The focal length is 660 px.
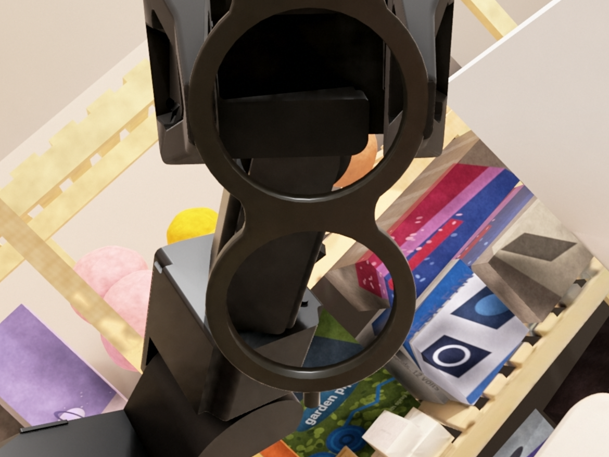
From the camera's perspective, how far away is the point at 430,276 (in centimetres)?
126.7

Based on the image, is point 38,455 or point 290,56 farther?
point 38,455

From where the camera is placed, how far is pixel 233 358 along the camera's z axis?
0.177 m

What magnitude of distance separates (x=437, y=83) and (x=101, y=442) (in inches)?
15.39

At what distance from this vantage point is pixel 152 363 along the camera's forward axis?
49.8 cm

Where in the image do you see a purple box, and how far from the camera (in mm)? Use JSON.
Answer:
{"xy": [30, 371], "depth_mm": 1049}

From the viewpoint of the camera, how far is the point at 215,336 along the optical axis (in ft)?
0.570

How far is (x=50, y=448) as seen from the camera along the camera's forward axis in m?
0.462

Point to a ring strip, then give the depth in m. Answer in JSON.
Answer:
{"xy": [286, 208], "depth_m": 0.160}

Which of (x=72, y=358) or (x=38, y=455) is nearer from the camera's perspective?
(x=38, y=455)

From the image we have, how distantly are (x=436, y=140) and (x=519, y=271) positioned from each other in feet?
3.742

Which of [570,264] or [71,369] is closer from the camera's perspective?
[71,369]

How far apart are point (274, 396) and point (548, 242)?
3.244ft

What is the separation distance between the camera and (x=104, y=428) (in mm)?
499

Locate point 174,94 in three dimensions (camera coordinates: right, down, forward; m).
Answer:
(-0.042, -0.044, 0.214)

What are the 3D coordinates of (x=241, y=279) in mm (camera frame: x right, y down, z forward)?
(-36, 29, 377)

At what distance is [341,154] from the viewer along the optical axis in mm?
232

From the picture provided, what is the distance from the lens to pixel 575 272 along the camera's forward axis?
4.319 feet

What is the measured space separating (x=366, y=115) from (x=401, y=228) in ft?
3.452
